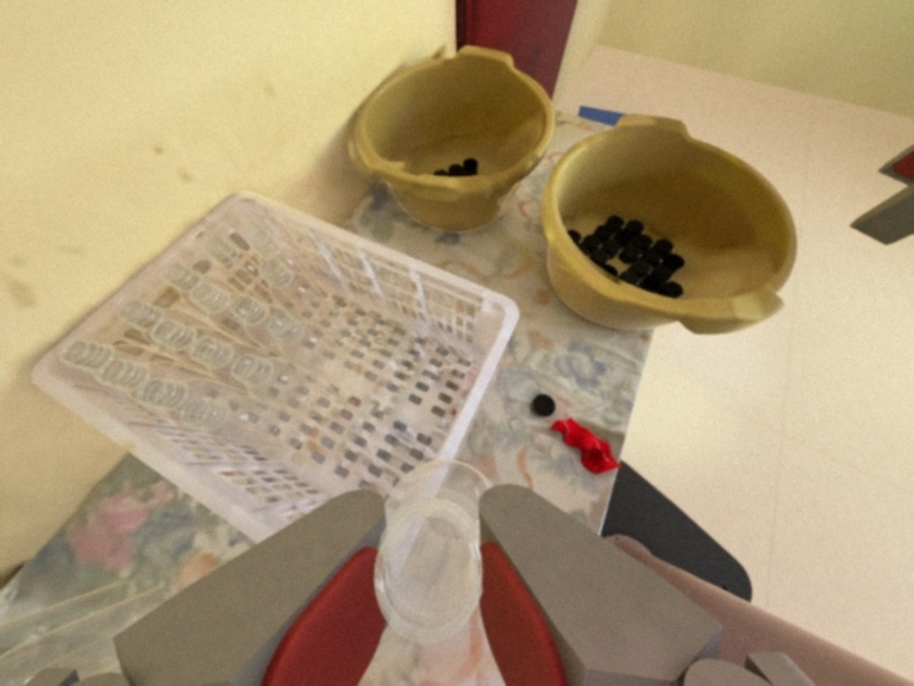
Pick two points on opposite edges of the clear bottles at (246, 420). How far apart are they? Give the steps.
True size: about 15.6 cm
Opposite edges: (179, 416), (308, 425)
Size in pixels = sqrt((308 - 179)^2 + (425 - 416)^2) = 129 px
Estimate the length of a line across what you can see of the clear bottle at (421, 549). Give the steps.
True size: about 2.6 cm
Opposite edges: (378, 545), (480, 555)
Size in pixels = sqrt((480 - 378)^2 + (555 - 545)^2) = 102 px
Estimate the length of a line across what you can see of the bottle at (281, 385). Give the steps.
True size: about 5.4 cm
Opposite edges: (276, 405), (290, 360)
Size in pixels = sqrt((290 - 276)^2 + (405 - 360)^2) = 47 px
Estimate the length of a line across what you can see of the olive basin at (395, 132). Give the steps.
True size: about 35.2 cm
Opposite edges: (393, 194), (521, 71)
Size in pixels = sqrt((521 - 393)^2 + (194 - 71)^2) = 178 px
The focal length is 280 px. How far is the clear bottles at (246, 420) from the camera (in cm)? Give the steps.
Distance from the camera = focal length * true size / size in pixels = 280 * 15.6 / 129 = 33.9 cm
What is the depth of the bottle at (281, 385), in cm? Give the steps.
Distance from the camera = focal length * true size / size in pixels = 280 * 5.4 / 47 = 32.2 cm
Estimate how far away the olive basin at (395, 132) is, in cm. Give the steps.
Distance from the camera = focal length * true size / size in pixels = 280 * 35.2 / 178 = 55.4 cm
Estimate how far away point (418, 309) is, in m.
0.45
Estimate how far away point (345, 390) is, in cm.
44.2
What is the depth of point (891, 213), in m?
0.26
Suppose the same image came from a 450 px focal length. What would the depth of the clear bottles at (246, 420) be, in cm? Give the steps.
Distance from the camera = focal length * true size / size in pixels = 450 * 15.6 / 129 = 54.4 cm
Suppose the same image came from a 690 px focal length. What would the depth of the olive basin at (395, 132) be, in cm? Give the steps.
Distance from the camera = focal length * true size / size in pixels = 690 * 35.2 / 178 = 136.4 cm
